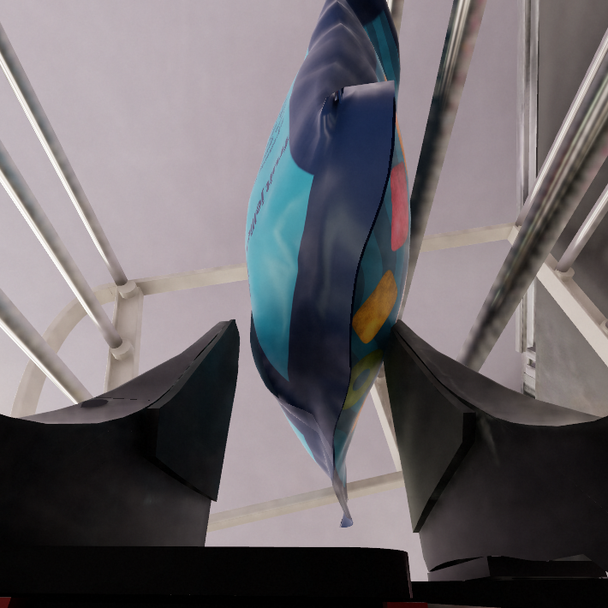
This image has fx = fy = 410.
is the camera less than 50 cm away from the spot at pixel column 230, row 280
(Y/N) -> Y.
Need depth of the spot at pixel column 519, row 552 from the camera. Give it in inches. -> 2.4
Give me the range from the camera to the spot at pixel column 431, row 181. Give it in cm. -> 14.6
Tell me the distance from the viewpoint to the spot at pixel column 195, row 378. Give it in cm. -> 10.1
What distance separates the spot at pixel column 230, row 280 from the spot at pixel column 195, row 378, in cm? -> 22.8
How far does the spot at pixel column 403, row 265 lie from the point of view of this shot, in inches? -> 4.7
